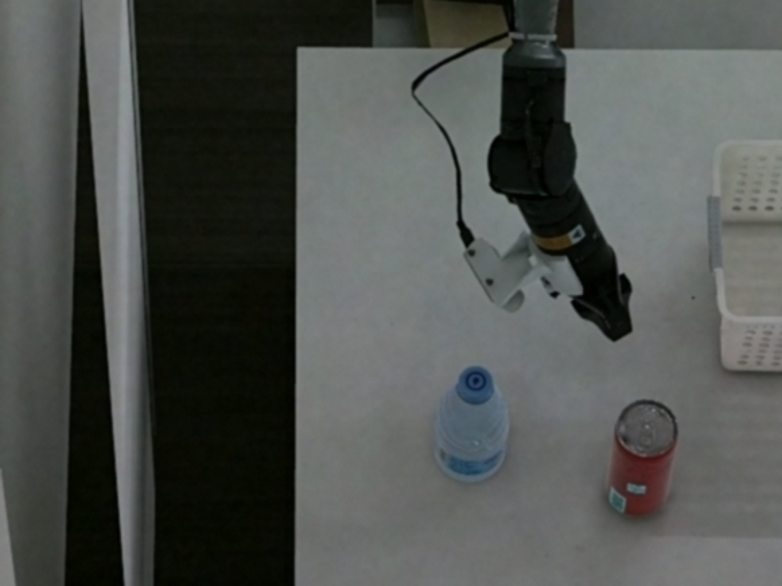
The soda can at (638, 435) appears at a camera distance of 4.41 metres.
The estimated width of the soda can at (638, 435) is 0.06 metres.
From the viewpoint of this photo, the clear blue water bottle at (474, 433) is 4.44 metres away.
